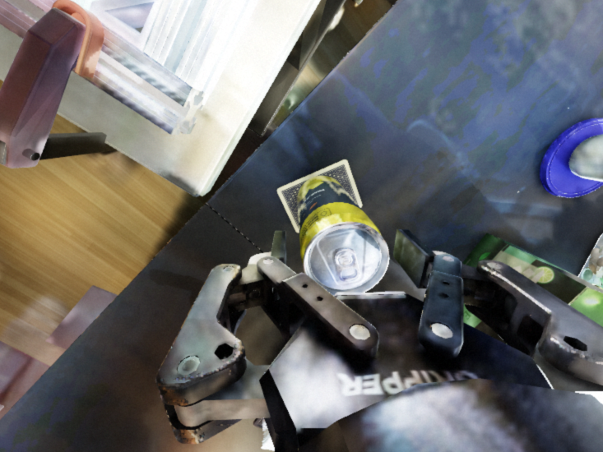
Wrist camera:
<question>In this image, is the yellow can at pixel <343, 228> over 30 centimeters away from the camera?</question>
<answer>Nope</answer>
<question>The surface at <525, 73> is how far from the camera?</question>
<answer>Close to 24.0 centimeters.</answer>
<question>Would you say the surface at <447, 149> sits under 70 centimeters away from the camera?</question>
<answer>Yep</answer>
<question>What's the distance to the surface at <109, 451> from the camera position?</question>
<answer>Depth: 47.2 centimeters.</answer>
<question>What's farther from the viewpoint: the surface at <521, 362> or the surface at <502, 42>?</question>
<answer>The surface at <502, 42> is farther.</answer>
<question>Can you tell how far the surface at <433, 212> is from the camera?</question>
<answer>Roughly 29.6 centimeters.</answer>
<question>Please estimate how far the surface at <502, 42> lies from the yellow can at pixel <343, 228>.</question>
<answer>Roughly 26.3 centimeters.</answer>
